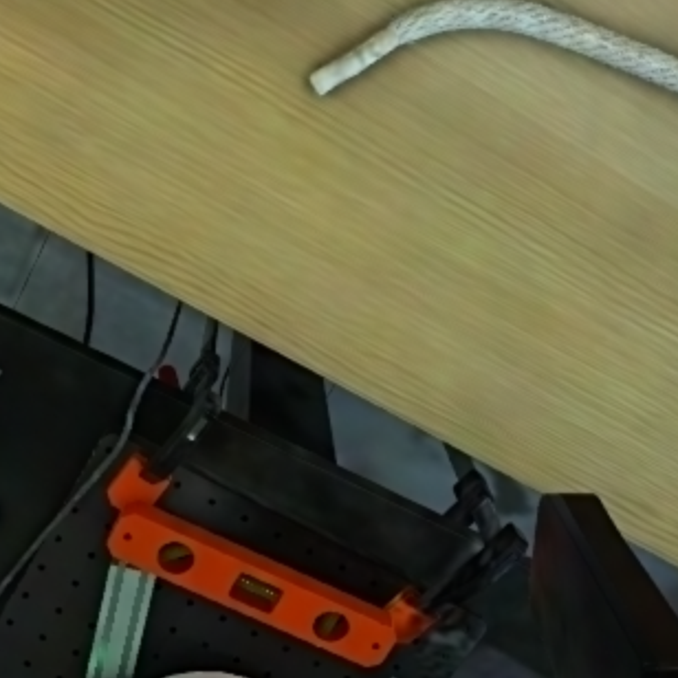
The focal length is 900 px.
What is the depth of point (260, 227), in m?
0.585
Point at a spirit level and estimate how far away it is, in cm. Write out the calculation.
Location: (291, 613)
Edge pixels: (114, 523), (393, 647)
Size in pixels = √((393 - 114)² + (647 - 523)²) = 305 px
Real size ≈ 20.3 cm
Distance from the camera = focal length · real size / size in pixels = 900 · 20.3 / 305 = 59.9 cm
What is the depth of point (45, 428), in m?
0.596
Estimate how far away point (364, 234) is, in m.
0.586
